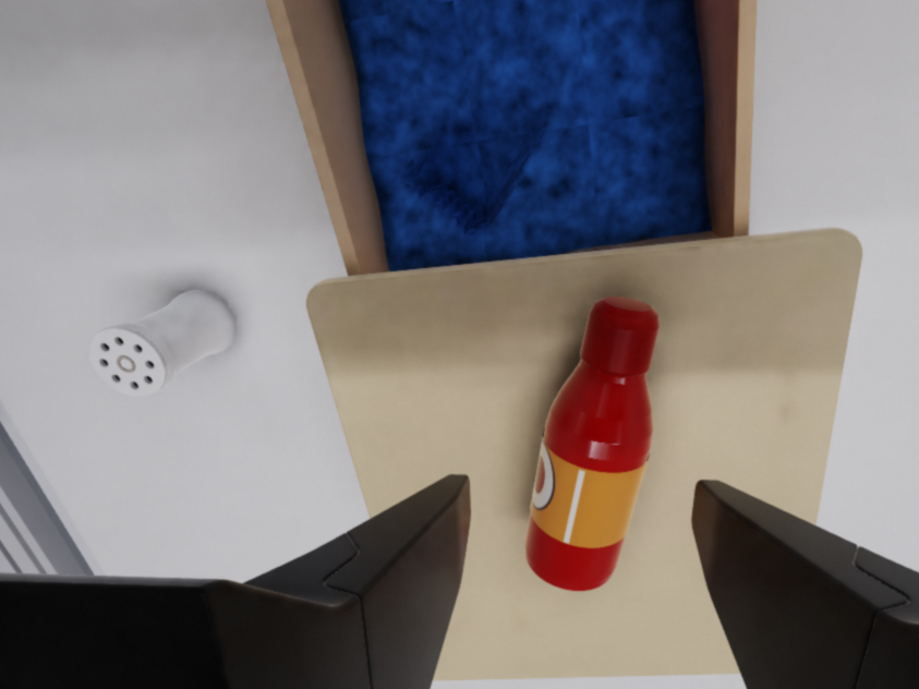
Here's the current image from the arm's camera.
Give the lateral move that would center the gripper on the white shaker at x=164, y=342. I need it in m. Maybe 0.159m left.
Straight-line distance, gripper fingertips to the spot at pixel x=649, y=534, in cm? 7.7cm in a straight line.
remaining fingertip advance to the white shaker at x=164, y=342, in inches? Roughly 4.3in ahead of the tips.
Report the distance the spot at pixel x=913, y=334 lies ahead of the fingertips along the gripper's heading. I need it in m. 0.153m more.
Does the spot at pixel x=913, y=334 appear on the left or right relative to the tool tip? I'm going with right.
